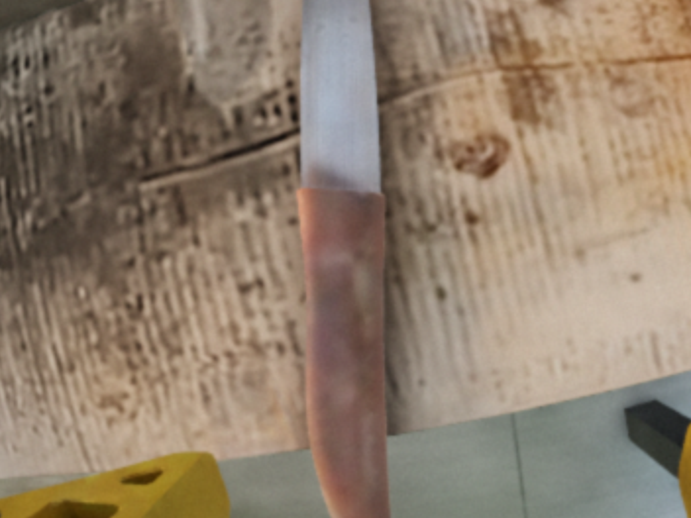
Operator: Which is closest to the gripper fingers — the spot at (356, 67) or the brown handled knife at (358, 389)?
Robot: The brown handled knife at (358, 389)
Operator: What's the depth of the spot at (338, 362) in this frame?
Robot: 15.5 cm
Operator: Which way is the spot at (338, 362), left or right of the gripper jaws?
Robot: Left
